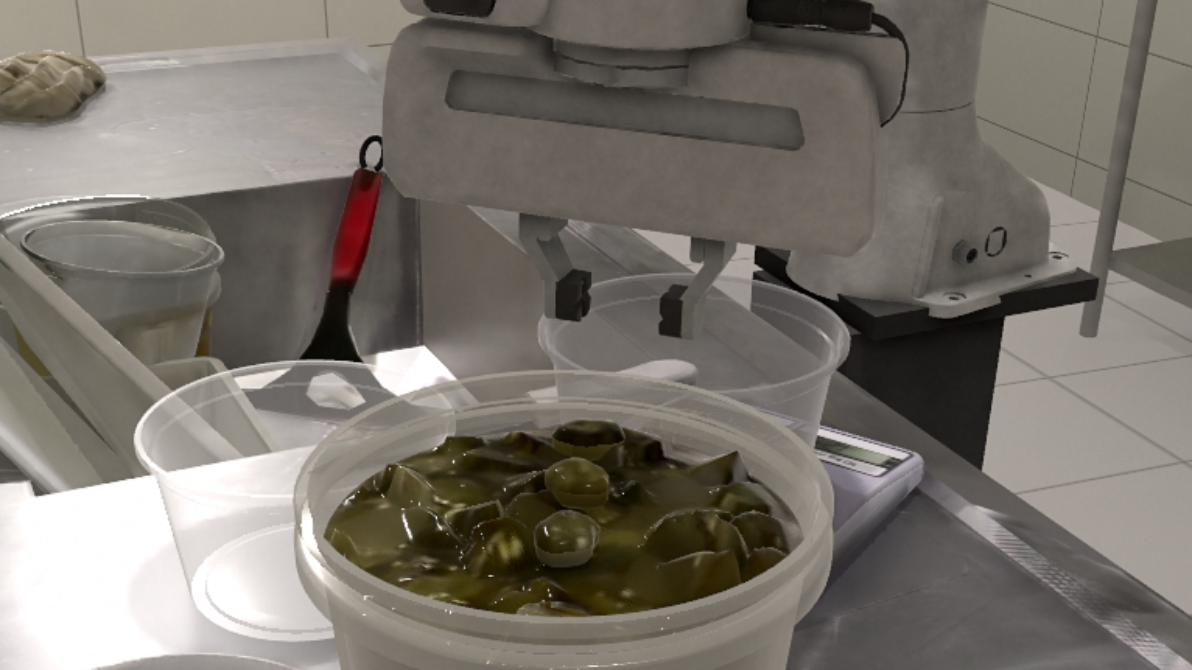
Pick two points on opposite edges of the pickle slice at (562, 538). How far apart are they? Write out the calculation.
Real size: about 2.4 cm
Endpoints: (533, 538), (598, 538)
Size in the image = 598 - 533 = 65 px
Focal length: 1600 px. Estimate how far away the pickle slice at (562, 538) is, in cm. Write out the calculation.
Distance from the camera = focal length * real size / size in the image = 1600 * 2.4 / 65 = 59.1 cm
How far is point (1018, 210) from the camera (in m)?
1.187
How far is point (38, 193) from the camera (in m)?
1.399
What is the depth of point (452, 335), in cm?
148.7
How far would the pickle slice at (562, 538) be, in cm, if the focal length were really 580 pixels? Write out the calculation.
Distance from the camera = focal length * real size / size in the image = 580 * 2.4 / 65 = 21.4 cm
